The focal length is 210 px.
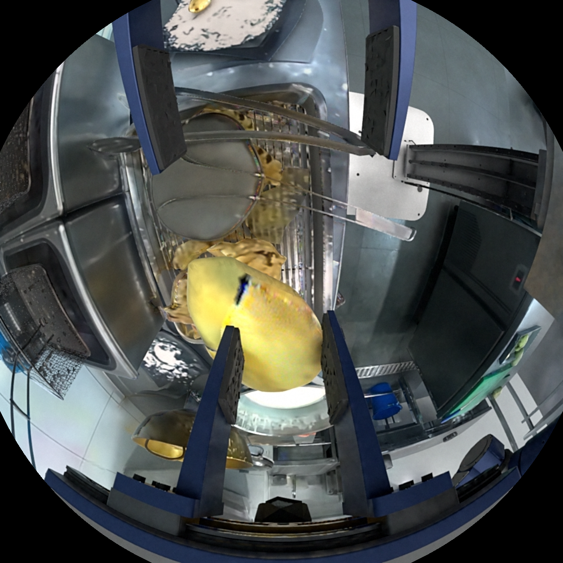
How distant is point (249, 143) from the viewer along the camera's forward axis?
0.662 ft

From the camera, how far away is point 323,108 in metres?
0.197

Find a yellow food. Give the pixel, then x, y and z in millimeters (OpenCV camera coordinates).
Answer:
[289, 342], at (4, 30, 100)

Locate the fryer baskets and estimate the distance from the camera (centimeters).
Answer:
[57,334], 23.3 centimeters

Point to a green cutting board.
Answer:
(480, 387)

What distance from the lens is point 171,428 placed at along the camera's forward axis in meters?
0.389

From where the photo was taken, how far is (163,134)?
0.186ft

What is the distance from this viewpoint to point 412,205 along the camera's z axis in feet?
2.559

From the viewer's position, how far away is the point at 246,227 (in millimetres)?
320

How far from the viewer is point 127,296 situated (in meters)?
0.272

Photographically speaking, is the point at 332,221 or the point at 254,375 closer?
the point at 254,375

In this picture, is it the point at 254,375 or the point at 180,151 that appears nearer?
the point at 180,151

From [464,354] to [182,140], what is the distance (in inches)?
53.33

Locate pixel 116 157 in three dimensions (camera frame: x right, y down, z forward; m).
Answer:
(-0.242, -0.182, 0.209)

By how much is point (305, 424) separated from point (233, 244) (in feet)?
1.712

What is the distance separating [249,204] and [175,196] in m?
0.110

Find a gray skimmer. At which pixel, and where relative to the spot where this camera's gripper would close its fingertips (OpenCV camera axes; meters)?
[204,199], offset (-0.098, -0.131, 0.131)

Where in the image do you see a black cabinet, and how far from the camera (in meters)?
(457, 351), 0.871 meters

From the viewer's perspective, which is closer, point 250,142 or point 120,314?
point 250,142

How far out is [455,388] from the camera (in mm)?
824

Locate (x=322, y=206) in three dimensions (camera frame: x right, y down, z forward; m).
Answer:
(0.053, -0.097, 0.264)

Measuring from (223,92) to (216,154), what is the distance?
3.42 inches
